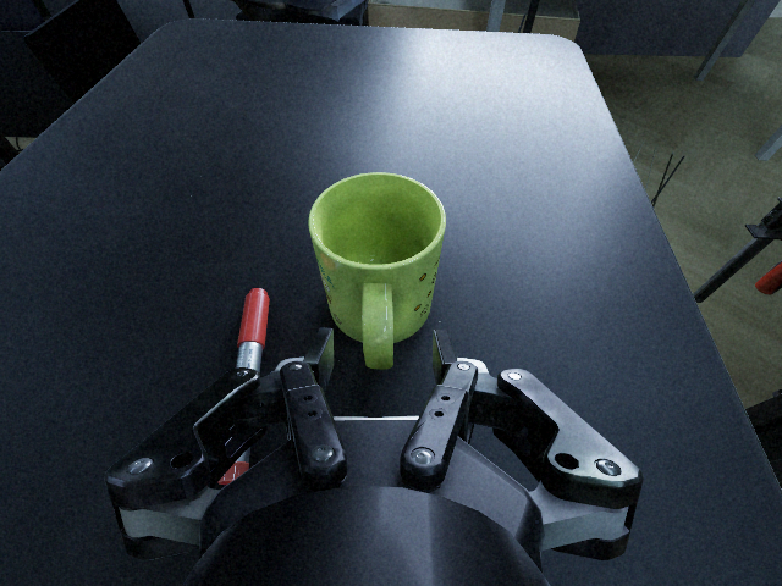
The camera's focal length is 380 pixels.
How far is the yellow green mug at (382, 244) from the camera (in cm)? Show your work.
Actual size ≈ 12.2 cm
Opposite edges: (364, 173), (407, 338)
Size in pixels = √((407 − 364)² + (338 − 173)²) = 171 px
Distance from the camera = focal length × actual size ÷ size in pixels = 380 × 12.2 ÷ 171 = 27.1 cm
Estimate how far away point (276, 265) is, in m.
0.335
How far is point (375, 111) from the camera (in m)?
0.484
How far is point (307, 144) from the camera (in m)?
0.441
